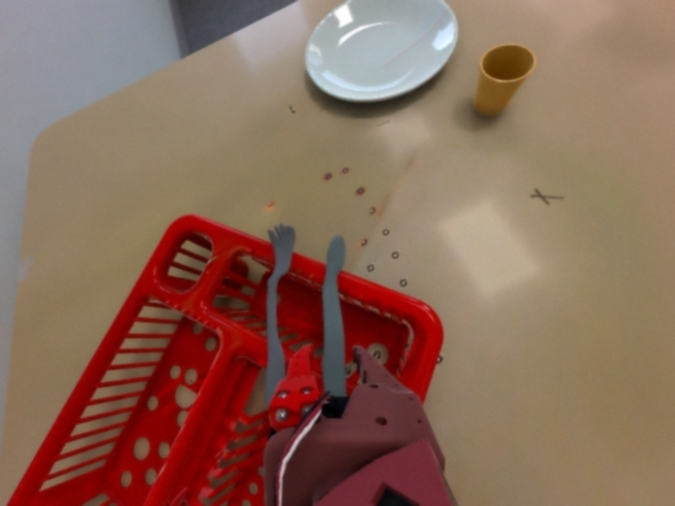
In camera coordinates, the grey utensil at (x=336, y=375) has a depth of 18 centimetres.
Depth-wise, of the white plate at (x=367, y=34) and the grey cutlery at (x=273, y=367), the nearer is the grey cutlery.
The z-distance from the camera to the red dish rack at (x=217, y=406) is 21 centimetres.
